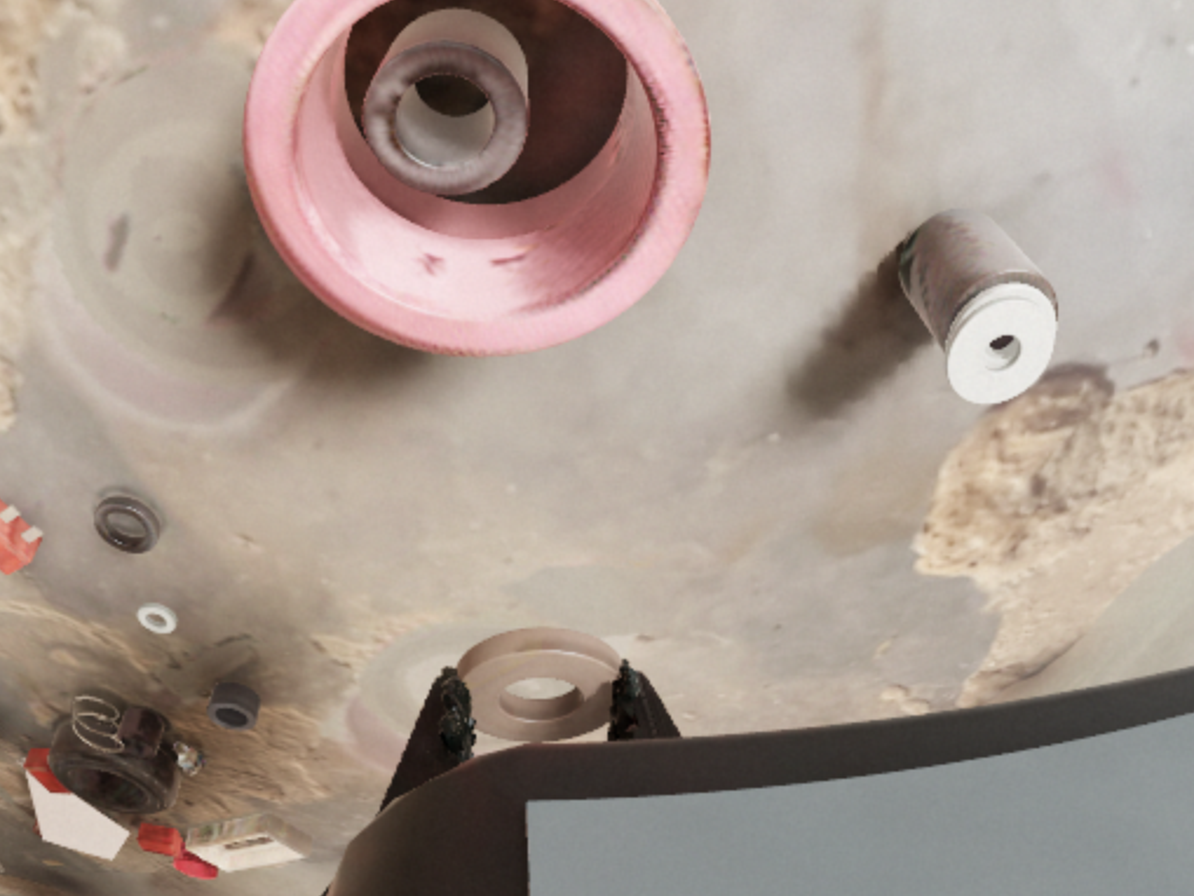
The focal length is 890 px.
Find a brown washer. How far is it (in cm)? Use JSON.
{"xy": [486, 672], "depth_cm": 11.4}
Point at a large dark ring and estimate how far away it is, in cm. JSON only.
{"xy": [113, 789], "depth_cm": 33.5}
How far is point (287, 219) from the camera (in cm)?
13.2
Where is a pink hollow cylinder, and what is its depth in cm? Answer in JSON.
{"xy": [315, 186], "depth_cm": 13.7}
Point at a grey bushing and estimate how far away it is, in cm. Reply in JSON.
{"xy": [406, 153], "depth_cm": 14.8}
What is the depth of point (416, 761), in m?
0.099
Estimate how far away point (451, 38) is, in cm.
13.8
